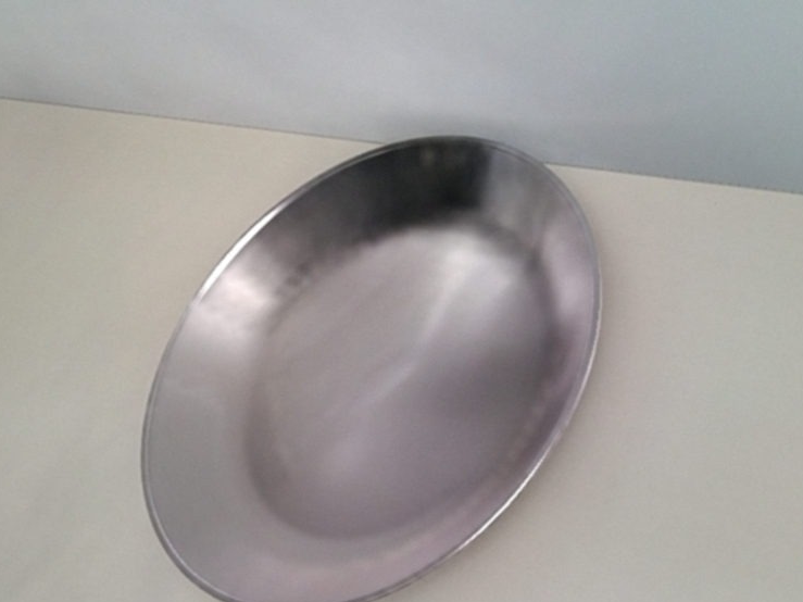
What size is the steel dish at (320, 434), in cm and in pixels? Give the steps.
Actual size ≈ 19.4 cm
Edge pixels: (178, 569), (563, 183)
Apparent size = √((563 − 178)² + (569 − 183)²) = 545 px
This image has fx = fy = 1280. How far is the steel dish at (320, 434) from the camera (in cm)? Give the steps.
Depth = focal length × actual size / apparent size = 1280 × 19.4 / 545 = 45.6 cm
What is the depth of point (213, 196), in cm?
59.9
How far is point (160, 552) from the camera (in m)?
0.498
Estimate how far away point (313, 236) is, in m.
0.528
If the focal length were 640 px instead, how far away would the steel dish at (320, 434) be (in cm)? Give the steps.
Depth = focal length × actual size / apparent size = 640 × 19.4 / 545 = 22.8 cm
